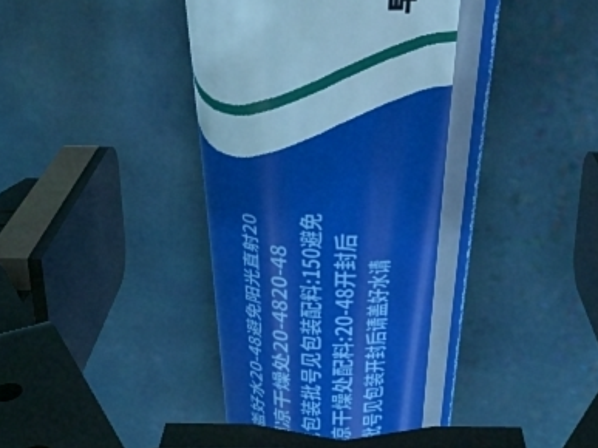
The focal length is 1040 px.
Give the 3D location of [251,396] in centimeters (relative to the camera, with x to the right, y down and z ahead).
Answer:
(-0.7, 2.7, 16.6)

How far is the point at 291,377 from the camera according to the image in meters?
0.160

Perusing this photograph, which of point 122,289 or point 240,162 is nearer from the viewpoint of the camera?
point 240,162

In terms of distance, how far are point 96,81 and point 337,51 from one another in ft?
0.165

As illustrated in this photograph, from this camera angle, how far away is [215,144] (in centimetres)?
15.7

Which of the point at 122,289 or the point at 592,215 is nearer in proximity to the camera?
the point at 592,215

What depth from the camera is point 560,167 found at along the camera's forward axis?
17.9 cm

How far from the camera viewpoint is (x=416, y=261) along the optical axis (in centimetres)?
15.4

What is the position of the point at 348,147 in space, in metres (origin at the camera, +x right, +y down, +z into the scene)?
(0.007, -0.011, 0.148)

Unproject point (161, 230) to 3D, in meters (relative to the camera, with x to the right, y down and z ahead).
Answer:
(-0.024, 0.001, 0.188)

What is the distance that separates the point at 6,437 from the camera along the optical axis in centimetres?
8.0

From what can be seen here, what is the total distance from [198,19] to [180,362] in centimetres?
7.4

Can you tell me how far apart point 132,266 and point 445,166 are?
0.067 m

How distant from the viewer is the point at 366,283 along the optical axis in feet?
0.505

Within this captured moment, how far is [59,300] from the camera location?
12.6 centimetres

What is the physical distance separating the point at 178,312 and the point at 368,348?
50 millimetres

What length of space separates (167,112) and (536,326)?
78mm

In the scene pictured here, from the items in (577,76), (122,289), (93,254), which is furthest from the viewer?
(122,289)

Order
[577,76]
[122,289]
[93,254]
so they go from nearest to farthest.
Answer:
[93,254] < [577,76] < [122,289]

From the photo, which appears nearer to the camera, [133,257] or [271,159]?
[271,159]

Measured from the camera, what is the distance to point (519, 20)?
16.7 centimetres

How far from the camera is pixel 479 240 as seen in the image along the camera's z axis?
186 millimetres

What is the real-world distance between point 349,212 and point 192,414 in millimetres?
73
